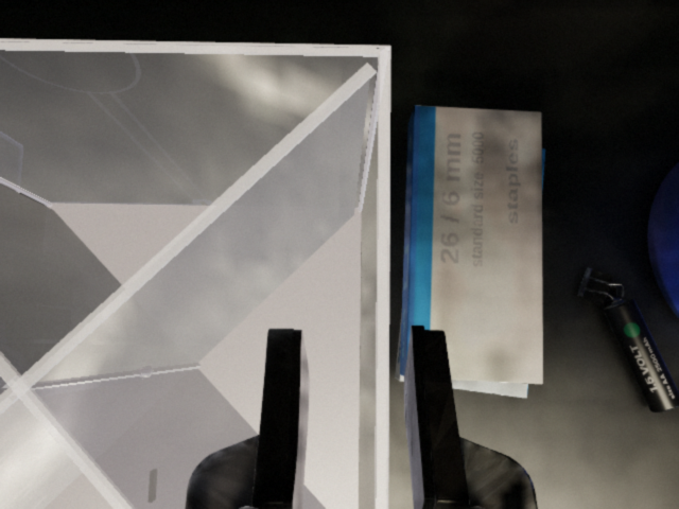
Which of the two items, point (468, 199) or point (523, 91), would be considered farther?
point (523, 91)

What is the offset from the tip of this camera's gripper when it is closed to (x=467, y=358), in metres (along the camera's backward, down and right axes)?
(-0.098, 0.018, 0.046)

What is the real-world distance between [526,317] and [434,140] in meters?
0.081

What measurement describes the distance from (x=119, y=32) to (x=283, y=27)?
0.083 m

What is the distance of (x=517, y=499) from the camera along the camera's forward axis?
100 mm

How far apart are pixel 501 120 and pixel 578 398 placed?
0.427 ft

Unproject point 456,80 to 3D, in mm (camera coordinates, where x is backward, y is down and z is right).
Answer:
(-292, -87, 58)

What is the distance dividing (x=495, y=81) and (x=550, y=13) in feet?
0.153

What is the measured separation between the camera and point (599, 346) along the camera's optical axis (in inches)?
10.68

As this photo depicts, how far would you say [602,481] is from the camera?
10.30 inches

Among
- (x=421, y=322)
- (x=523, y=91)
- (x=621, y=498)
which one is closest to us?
(x=421, y=322)

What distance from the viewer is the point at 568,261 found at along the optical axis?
277 mm

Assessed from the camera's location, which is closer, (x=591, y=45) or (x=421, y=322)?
(x=421, y=322)

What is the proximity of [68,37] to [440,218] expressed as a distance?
0.209 m

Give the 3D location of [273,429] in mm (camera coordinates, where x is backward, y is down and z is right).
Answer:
(-106, 32, -12)

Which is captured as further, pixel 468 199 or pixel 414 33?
pixel 414 33

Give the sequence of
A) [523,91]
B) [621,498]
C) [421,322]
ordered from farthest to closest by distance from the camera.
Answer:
1. [523,91]
2. [621,498]
3. [421,322]

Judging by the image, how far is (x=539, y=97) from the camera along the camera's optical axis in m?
0.290

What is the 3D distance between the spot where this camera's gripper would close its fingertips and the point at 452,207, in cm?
12.3

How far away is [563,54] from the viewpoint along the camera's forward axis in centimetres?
29.4

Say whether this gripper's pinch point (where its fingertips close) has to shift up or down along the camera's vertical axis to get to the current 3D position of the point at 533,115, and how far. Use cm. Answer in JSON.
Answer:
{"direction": "up", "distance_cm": 8.1}

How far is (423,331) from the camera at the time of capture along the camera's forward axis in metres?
0.121

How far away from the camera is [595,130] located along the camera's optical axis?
28.8 cm

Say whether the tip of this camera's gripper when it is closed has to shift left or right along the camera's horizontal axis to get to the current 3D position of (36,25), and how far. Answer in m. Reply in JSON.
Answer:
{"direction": "left", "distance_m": 0.156}

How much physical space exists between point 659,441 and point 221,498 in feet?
0.774

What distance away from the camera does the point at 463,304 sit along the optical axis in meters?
0.232

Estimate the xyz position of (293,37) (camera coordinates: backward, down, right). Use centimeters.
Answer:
(-29.5, -10.9, -2.3)
